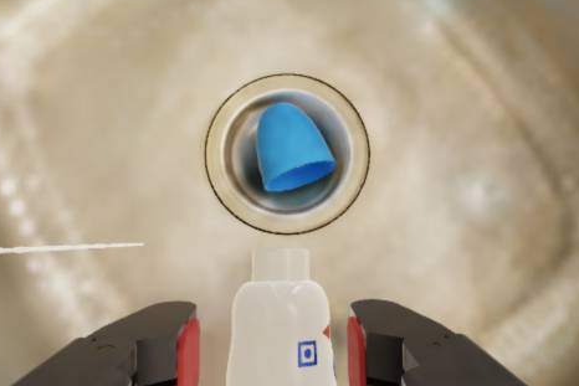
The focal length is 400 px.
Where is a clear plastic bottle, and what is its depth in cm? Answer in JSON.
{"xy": [265, 382], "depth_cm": 19.1}
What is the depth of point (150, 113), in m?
0.29
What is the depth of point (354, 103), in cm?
29.1
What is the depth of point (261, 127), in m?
0.28
